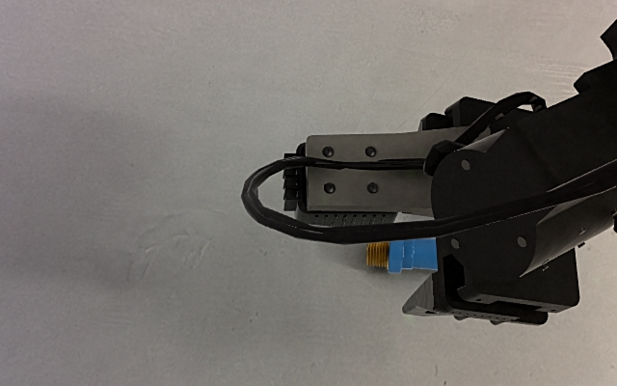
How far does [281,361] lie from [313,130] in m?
0.156

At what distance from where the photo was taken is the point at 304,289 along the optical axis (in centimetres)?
85.8

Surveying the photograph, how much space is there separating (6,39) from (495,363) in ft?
1.306

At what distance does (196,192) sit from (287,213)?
6.3cm

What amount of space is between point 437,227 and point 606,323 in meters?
0.446

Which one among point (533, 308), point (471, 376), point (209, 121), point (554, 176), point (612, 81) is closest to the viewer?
point (554, 176)

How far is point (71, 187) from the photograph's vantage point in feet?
2.903

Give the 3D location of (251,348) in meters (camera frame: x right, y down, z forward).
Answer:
(-0.037, 0.100, 0.850)

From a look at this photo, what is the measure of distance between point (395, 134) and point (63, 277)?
1.085 feet

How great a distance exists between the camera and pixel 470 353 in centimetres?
84.2

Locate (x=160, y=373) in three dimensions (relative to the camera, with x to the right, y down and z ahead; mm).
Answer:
(-95, 116, 849)

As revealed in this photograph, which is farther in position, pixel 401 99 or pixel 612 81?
pixel 401 99

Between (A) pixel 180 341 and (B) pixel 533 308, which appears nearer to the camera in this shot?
(B) pixel 533 308

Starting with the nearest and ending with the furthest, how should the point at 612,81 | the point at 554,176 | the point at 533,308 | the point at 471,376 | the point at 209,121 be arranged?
1. the point at 554,176
2. the point at 612,81
3. the point at 533,308
4. the point at 471,376
5. the point at 209,121

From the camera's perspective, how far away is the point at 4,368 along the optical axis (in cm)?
85.5

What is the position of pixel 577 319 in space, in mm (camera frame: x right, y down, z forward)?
(171, 81, 844)

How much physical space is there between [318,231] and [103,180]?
1.437 ft

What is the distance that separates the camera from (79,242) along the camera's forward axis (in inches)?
34.43

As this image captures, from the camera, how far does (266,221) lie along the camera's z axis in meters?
0.502

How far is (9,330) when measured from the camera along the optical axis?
2.826ft

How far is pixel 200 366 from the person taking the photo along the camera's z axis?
0.849 meters

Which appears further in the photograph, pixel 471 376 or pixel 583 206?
pixel 471 376

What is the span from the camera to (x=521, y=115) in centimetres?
67.3
